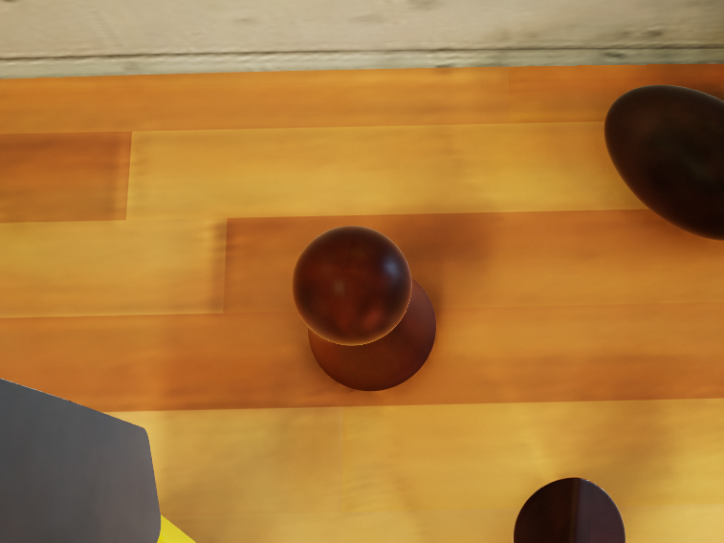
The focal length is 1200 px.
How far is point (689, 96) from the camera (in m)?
0.35
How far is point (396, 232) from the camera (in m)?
0.38
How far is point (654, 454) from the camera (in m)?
0.36
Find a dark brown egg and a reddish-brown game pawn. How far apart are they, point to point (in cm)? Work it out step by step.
Dark brown egg: pixel (707, 159), depth ≈ 34.1 cm
Reddish-brown game pawn: pixel (355, 286), depth ≈ 29.6 cm
Offset across the image ≈ 10.0 cm
Depth offset = 34.1 − 29.6 = 4.5 cm
Straight-line distance = √(offset across the image² + depth offset²) = √(10.0² + 4.5²) = 11.0 cm
